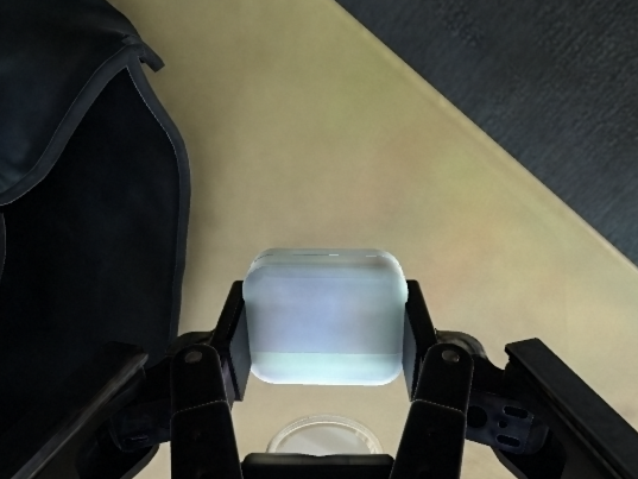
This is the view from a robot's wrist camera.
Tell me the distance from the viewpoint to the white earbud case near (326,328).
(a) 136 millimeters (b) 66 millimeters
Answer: a
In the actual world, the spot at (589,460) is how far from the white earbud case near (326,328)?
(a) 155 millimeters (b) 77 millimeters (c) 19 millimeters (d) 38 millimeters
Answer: b
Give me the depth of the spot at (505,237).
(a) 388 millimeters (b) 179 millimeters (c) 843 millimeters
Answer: b
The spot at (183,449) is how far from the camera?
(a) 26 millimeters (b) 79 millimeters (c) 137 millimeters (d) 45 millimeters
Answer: b
